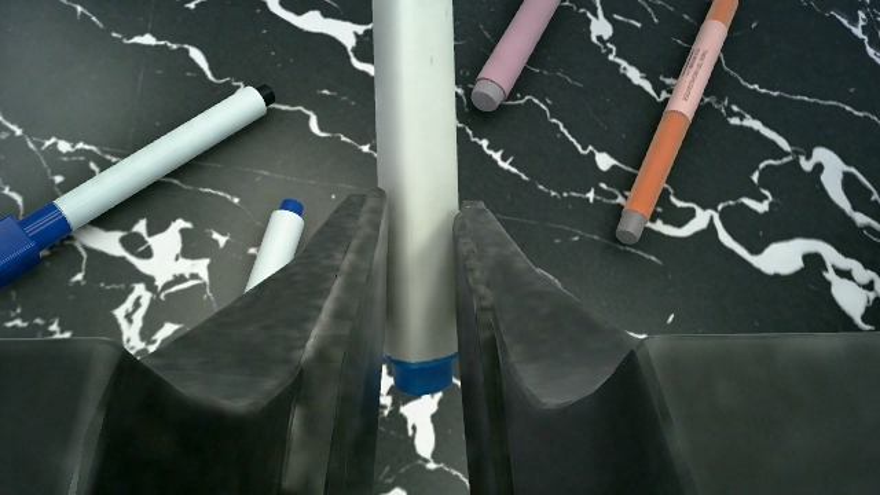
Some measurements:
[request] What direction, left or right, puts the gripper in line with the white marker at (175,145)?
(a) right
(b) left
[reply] b
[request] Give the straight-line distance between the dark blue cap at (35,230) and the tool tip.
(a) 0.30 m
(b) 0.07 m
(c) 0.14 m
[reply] c
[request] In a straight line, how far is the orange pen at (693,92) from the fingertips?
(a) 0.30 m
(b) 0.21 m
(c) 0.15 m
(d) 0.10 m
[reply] b
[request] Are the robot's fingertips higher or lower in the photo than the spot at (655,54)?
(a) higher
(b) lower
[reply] b
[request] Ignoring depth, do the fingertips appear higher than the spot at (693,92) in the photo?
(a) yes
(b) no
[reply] b
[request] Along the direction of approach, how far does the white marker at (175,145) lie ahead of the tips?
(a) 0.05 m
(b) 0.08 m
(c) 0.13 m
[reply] b
